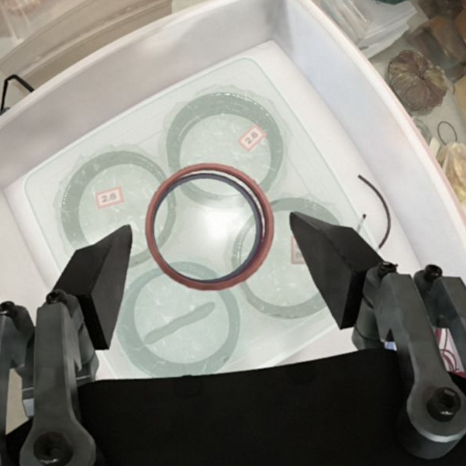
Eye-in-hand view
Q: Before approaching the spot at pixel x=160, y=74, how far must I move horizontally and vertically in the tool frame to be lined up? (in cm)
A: Left: 2.6 cm and up: 6.3 cm
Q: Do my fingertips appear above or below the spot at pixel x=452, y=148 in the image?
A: Below
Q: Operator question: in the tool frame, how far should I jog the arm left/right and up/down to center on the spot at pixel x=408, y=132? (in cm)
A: Right: 10.7 cm and up: 4.2 cm
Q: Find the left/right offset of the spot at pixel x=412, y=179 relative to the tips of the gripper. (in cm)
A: Right: 11.6 cm
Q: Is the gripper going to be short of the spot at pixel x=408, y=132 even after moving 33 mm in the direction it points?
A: No
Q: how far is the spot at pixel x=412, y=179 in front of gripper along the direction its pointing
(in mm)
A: 22 mm
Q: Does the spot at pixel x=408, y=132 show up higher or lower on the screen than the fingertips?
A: Higher
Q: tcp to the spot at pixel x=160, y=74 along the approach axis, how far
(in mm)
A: 75 mm
